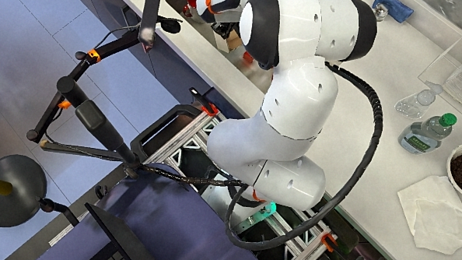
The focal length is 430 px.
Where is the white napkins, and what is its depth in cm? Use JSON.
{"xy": [442, 221], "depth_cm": 112.8}
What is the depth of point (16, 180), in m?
2.035
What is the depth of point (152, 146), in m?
1.287
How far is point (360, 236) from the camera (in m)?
1.246
